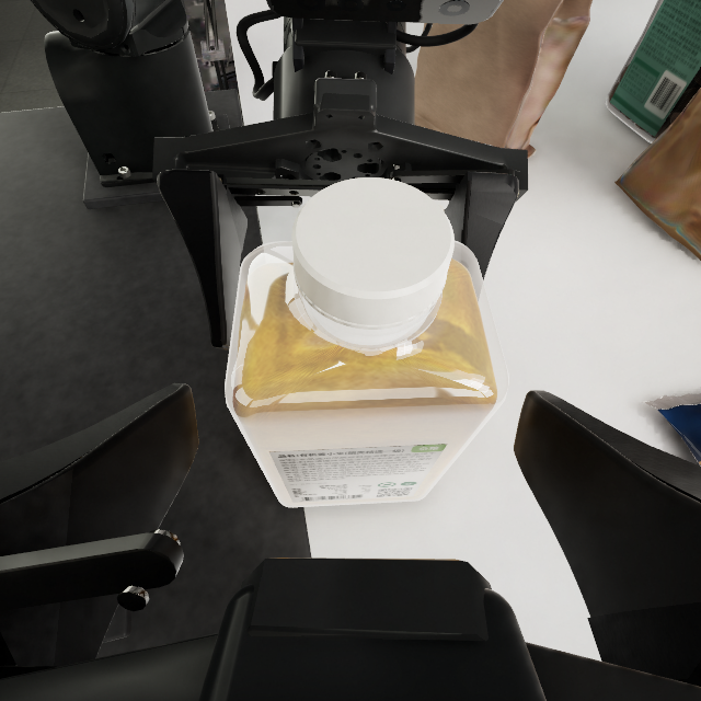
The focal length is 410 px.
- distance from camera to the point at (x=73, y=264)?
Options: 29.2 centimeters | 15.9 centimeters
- 29.2 centimeters
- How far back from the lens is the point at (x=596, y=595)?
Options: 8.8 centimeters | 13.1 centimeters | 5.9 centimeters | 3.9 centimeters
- 8.8 centimeters
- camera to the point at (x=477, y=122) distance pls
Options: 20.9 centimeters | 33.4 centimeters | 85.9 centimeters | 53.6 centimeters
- 33.4 centimeters
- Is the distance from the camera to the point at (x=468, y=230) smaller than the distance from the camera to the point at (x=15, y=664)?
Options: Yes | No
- No
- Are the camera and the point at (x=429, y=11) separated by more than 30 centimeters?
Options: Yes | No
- No
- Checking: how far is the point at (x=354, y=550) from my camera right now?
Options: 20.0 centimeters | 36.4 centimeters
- 20.0 centimeters
